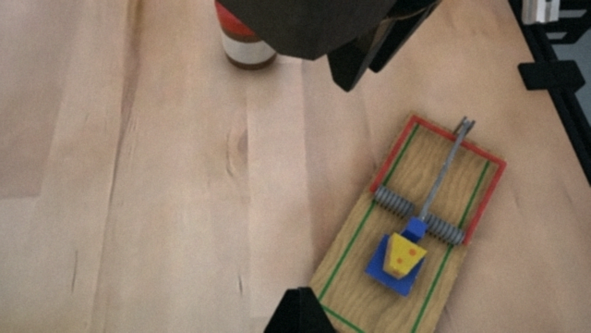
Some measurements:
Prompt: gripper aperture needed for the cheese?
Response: 18 millimeters

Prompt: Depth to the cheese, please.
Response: 208 millimeters

